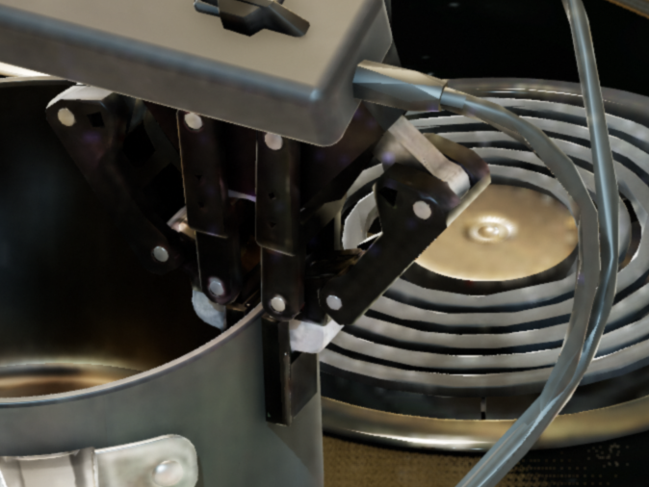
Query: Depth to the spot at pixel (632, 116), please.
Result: about 159 cm
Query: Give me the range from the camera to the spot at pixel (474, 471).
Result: about 113 cm
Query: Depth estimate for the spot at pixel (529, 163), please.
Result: about 155 cm
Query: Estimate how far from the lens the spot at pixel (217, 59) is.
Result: about 110 cm
